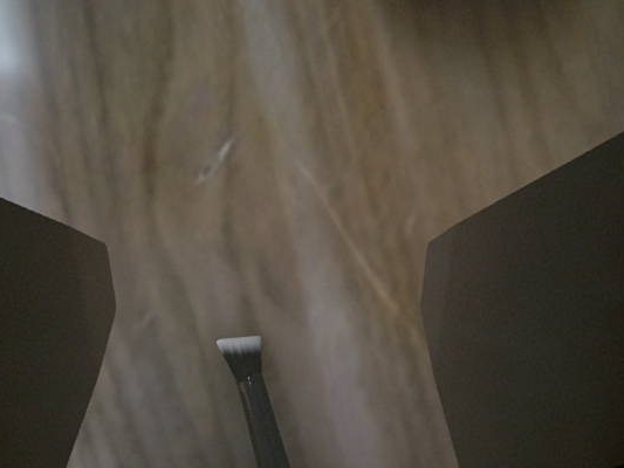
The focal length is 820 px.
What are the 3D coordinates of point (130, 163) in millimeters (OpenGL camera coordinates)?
(-45, 18, -203)

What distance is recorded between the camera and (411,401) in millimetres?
218

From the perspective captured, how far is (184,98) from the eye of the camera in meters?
0.20

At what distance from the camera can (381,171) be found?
0.22 metres

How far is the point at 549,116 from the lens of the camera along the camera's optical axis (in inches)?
8.85

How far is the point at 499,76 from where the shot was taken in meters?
0.22

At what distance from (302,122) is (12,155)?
7.2cm

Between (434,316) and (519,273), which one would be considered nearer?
(519,273)

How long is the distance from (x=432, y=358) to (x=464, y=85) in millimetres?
128

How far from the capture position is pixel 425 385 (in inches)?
8.61

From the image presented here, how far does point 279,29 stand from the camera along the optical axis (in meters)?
0.21

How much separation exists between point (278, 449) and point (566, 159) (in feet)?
0.36

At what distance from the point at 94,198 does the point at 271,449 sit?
7.6 centimetres

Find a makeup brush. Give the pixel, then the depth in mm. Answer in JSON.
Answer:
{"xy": [238, 360], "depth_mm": 201}

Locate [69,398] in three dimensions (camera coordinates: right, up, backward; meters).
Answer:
(-0.028, -0.019, -0.094)

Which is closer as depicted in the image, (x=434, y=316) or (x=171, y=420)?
(x=434, y=316)

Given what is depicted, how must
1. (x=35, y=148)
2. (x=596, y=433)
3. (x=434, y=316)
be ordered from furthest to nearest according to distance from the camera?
(x=35, y=148) → (x=434, y=316) → (x=596, y=433)

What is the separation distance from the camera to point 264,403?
0.20 metres
